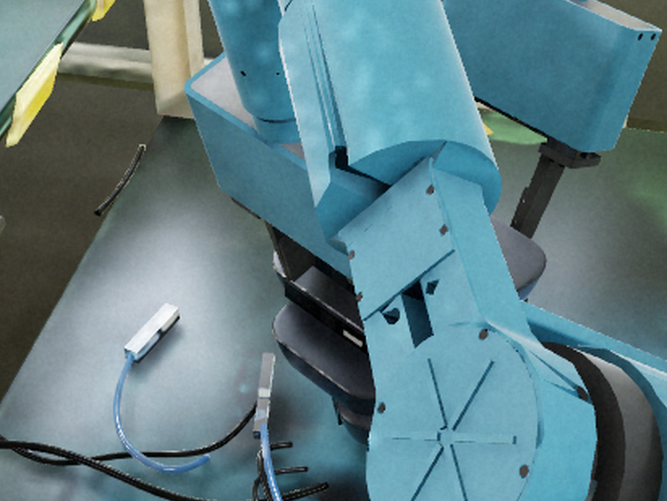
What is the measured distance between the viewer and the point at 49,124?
252.2 centimetres

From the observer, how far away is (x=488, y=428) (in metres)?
0.37

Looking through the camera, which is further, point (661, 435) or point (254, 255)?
point (254, 255)

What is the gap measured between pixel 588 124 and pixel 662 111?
1.685ft

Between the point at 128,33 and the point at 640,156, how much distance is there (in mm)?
580

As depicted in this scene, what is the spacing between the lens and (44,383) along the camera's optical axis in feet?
3.07

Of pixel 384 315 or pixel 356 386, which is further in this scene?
pixel 356 386

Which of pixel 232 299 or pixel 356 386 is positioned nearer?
pixel 356 386

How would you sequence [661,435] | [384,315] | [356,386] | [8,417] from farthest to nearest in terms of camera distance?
[8,417]
[356,386]
[384,315]
[661,435]

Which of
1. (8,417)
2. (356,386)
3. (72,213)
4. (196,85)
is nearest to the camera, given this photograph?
(196,85)

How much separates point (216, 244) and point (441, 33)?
0.61 meters

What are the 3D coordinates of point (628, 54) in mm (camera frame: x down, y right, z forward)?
(-120, 181, 756)

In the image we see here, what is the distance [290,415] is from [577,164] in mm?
282

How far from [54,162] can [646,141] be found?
4.979ft

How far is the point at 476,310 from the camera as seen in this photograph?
0.38 meters

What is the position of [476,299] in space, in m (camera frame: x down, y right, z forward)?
(0.015, 0.045, 0.386)

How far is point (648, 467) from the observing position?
1.238 ft

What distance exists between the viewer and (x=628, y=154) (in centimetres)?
114.4

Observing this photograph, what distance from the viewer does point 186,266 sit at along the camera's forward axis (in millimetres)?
1032

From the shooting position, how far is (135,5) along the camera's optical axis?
141.6 centimetres

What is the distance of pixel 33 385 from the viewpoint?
93.3cm

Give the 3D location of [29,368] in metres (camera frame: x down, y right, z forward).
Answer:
(0.089, -0.230, 0.946)

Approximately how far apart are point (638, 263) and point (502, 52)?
302 mm
